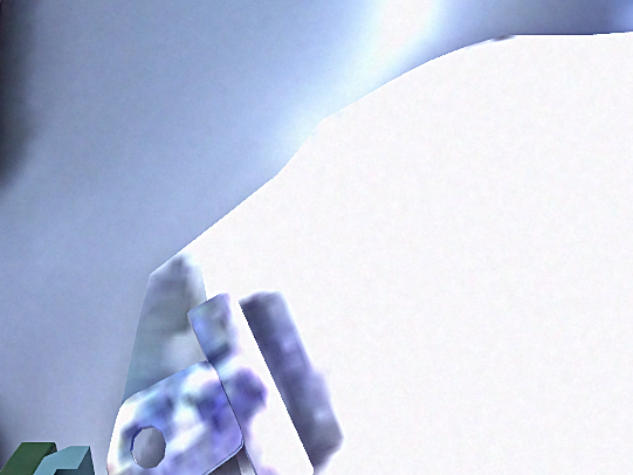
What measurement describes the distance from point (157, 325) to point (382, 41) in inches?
5.19

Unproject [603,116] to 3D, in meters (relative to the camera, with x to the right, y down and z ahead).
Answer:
(0.099, -0.042, 0.333)

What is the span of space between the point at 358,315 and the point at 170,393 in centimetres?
6.3

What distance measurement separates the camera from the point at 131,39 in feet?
1.24

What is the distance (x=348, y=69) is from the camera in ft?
1.18

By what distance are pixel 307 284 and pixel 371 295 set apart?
2.1cm

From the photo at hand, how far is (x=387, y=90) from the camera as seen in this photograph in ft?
1.14

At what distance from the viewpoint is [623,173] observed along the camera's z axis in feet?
1.06

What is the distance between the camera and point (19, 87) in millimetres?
373

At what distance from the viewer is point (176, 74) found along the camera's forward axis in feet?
1.21

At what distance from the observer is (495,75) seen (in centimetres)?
34.5

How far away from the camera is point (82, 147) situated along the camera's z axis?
35.9 centimetres

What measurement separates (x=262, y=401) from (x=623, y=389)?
0.363 feet

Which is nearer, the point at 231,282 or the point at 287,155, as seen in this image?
the point at 231,282

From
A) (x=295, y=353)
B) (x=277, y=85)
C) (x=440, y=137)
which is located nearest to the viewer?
(x=295, y=353)

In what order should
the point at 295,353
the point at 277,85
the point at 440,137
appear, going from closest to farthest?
1. the point at 295,353
2. the point at 440,137
3. the point at 277,85

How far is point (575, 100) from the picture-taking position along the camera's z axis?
0.34 m

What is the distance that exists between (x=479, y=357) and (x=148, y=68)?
0.16 meters

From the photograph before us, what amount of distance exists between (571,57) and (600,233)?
0.07 m

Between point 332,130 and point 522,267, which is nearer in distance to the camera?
point 522,267

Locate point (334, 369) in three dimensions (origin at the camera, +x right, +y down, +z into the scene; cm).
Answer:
(0.5, 4.1, 30.7)

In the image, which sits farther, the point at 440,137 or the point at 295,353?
the point at 440,137

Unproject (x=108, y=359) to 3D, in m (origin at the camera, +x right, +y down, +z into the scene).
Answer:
(-0.067, 0.040, 0.324)
